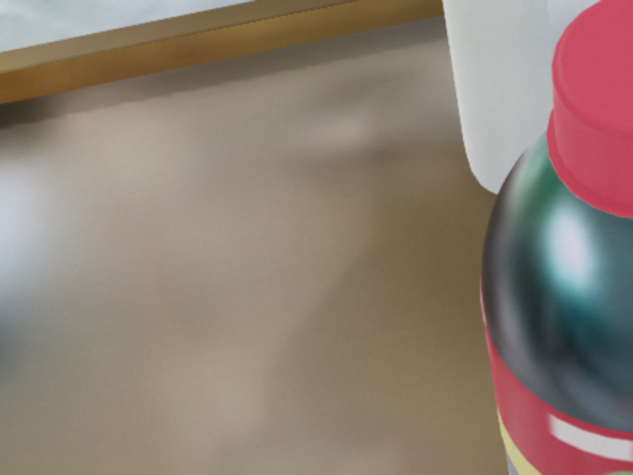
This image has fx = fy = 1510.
If I drew a straight line from the spot at x=276, y=28 to the spot at x=607, y=110, how long would it be? Measure in inches. Digits only.
12.6
Camera-to-spot at x=166, y=38 range? Measure in inches. Digits only.
21.2
Looking at this photo, what's the depth of the spot at x=628, y=207? Measure in inches. Digits only.
9.5
Compute the depth of the spot at x=350, y=145 in camera coordinates. Measure in inches. Digits only.
20.5
Along the viewing direction, how far away is the spot at x=108, y=451? Measure in inches. Digits only.
18.6
Which has the larger depth value, the spot at x=276, y=28 or the spot at x=607, y=110?
spot at x=276, y=28
Camera-to-spot at x=522, y=157 range? Measure in inches. Digits only.
10.8
